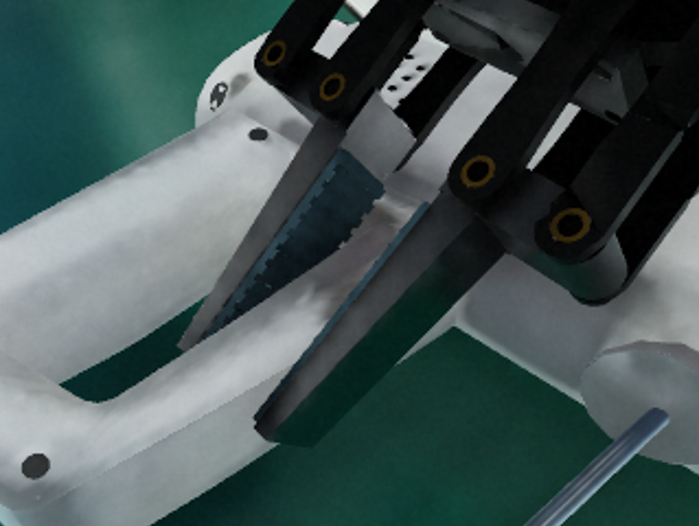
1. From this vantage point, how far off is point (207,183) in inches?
Somewhere near 7.7 inches.
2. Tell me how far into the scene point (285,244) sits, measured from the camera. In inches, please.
Estimated at 6.5 inches.
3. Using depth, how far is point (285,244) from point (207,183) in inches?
approx 1.7 inches
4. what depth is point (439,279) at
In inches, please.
Maybe 6.1 inches.
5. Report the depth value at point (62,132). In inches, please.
It's roughly 13.2 inches from the lens.
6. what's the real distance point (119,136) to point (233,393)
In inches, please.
Around 9.0 inches, point to point.
